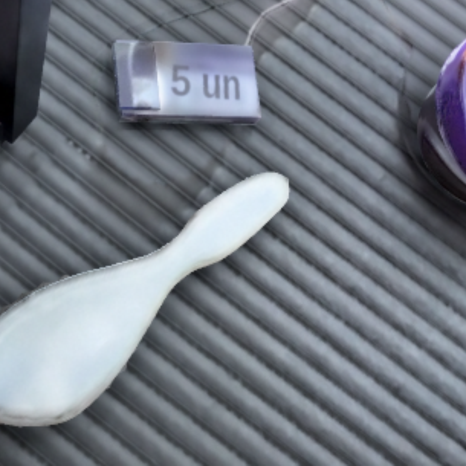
Input: How far should the jaws open to grab the purple blade pack at <207, 86> in m?
Output: I'd say 0.032 m.
Input: For the log: distance between the white handled brush at <38, 356> and the purple blade pack at <207, 86> in m?
Output: I get 0.124 m.
Input: How far back from the lens is the purple blade pack at <207, 86> in m?
Output: Approximately 0.355 m.
Input: Along whichever side is longest, how long is the purple blade pack at <207, 86> in m?
Output: 0.057 m end to end.
